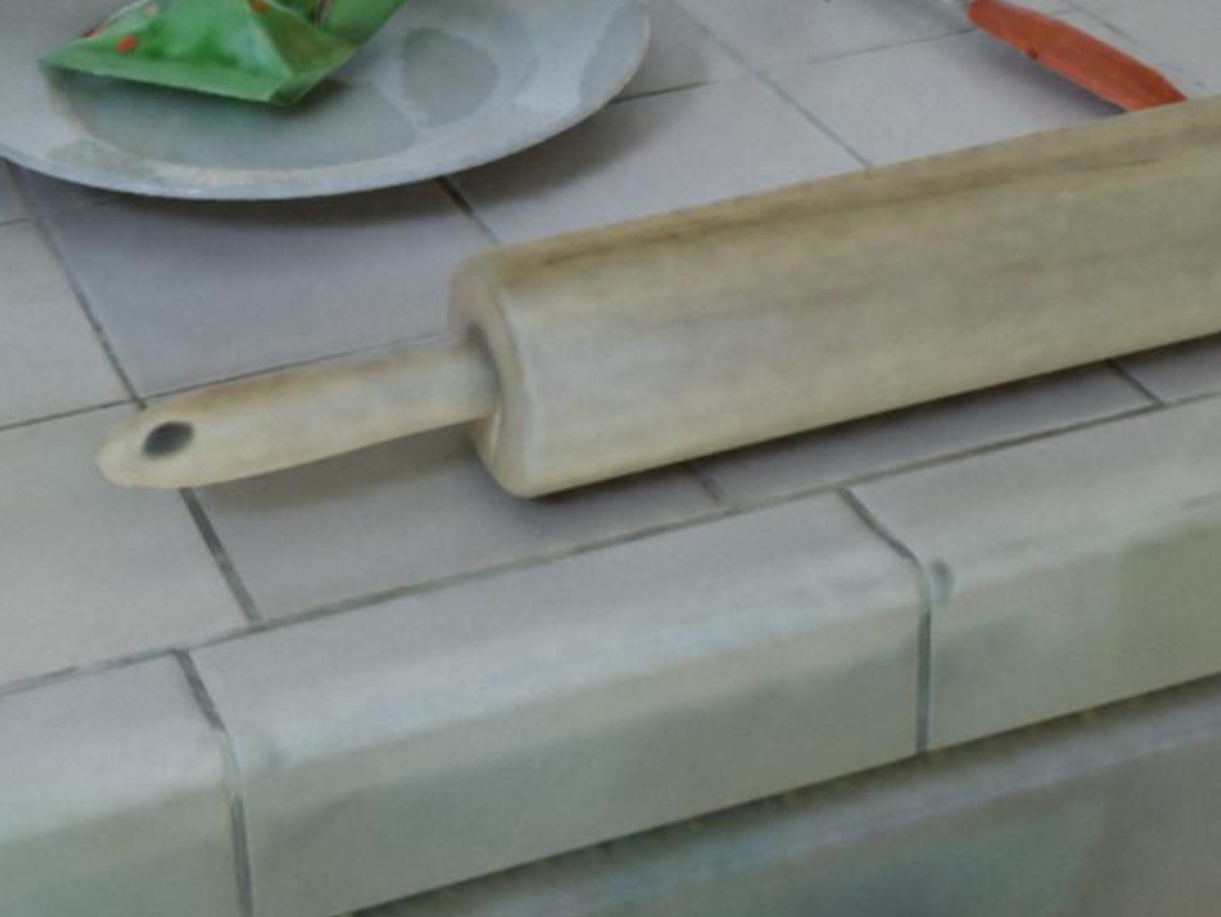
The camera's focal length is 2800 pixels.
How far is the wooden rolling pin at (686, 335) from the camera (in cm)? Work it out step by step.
Actual size ≈ 5.5 cm
Endpoints: (660, 212), (711, 452)
Size in the image = √((711 − 660)² + (452 − 212)²) = 245 px
Depth = focal length × actual size / size in the image = 2800 × 5.5 / 245 = 62.9 cm
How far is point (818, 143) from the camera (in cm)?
80.3
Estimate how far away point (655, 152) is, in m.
0.805
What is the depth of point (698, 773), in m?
0.603
